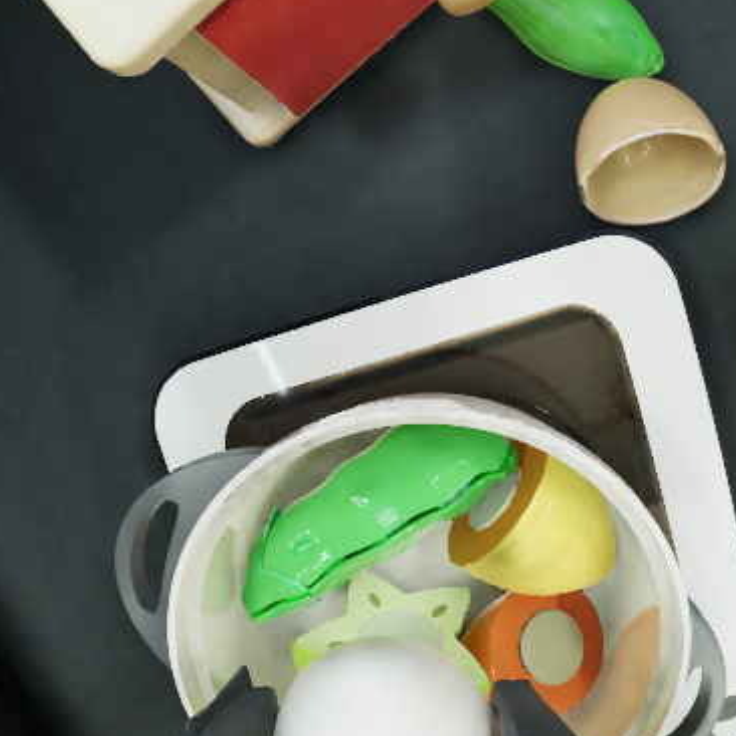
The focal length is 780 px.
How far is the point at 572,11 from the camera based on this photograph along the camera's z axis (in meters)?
0.21

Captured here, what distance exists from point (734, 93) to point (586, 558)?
0.503ft

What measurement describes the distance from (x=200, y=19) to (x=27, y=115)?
14.6cm

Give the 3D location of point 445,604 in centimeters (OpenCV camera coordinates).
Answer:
(2.0, 6.2, 20.0)

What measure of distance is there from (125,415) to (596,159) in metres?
0.17

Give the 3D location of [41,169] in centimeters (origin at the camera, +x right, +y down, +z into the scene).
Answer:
(-11.5, -6.7, 25.1)

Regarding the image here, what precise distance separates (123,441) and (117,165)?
93 mm

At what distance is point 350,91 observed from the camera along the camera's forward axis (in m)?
0.23

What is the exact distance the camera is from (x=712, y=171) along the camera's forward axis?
20.4cm

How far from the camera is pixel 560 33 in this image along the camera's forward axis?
0.707ft

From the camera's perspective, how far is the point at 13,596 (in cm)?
27.5

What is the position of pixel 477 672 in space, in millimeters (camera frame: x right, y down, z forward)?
(26, 75, 181)

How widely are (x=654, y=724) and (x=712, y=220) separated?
0.15 m

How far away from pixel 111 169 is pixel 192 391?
86mm

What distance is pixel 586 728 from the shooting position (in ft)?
0.60

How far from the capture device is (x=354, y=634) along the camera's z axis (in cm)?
19.0

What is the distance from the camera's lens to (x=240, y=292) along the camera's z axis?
0.813 feet

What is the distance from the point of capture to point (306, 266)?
244mm
